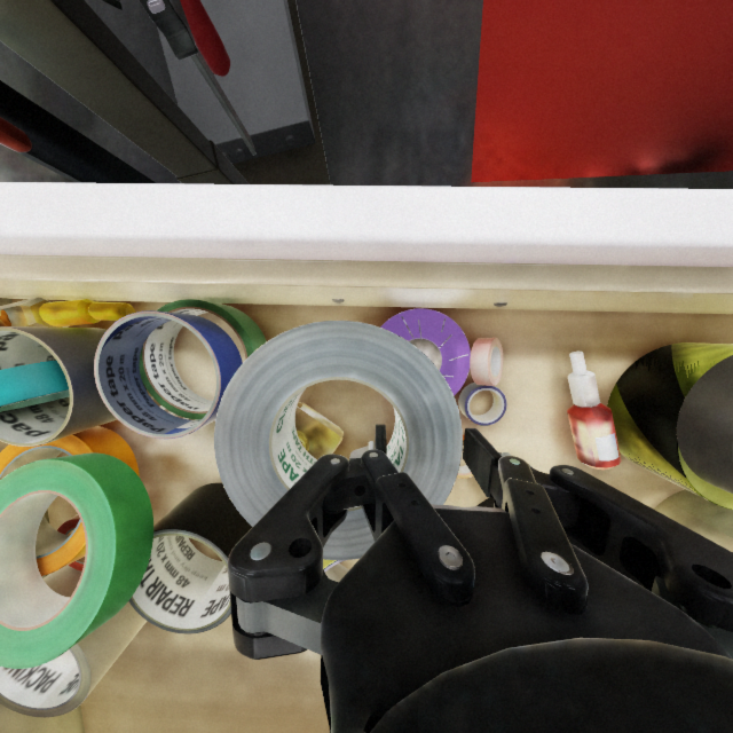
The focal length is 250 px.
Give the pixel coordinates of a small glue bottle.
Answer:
[588,441]

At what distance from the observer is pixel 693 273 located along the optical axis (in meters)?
0.109

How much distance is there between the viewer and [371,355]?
132mm

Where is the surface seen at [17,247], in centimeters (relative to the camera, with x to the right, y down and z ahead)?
(-15.2, -5.2, 10.8)

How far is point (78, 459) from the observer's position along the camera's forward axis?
16.7 cm

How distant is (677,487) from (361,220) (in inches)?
13.15

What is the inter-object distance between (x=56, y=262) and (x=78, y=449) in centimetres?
15.2

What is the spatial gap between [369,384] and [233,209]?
0.309 ft

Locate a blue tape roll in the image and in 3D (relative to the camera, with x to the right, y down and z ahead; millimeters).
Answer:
(136, 415), at (-157, 33, 169)

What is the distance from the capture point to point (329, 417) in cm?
21.3

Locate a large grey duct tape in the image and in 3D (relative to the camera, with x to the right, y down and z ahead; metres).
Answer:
(272, 388), at (-0.051, 0.012, 0.133)

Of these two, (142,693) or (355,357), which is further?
(142,693)

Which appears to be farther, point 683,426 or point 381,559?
point 683,426

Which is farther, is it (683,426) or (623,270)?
(683,426)

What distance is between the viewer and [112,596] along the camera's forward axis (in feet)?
0.487

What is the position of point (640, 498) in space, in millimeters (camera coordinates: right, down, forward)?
(238, 115, 214)

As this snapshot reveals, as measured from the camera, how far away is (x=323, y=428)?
0.196 metres

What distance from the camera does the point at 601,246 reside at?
8.9cm

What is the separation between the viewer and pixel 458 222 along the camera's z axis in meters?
0.088

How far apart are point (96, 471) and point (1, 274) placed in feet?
0.398

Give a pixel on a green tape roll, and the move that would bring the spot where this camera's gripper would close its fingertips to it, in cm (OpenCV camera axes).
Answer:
(115, 496), offset (-19.8, 3.6, -0.3)
